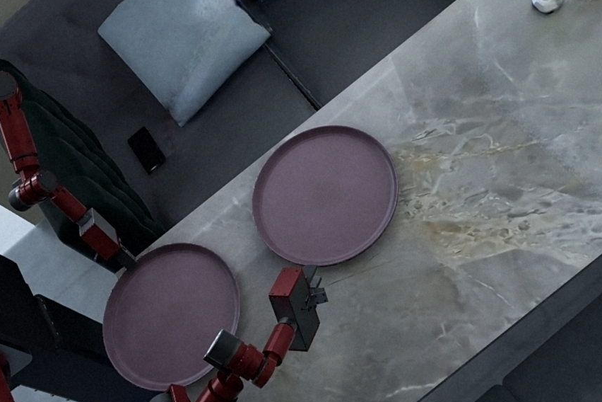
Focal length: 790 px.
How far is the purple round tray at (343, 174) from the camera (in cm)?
181.8
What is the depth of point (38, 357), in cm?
174.0
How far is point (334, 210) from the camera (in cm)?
181.0
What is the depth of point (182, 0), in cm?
234.8
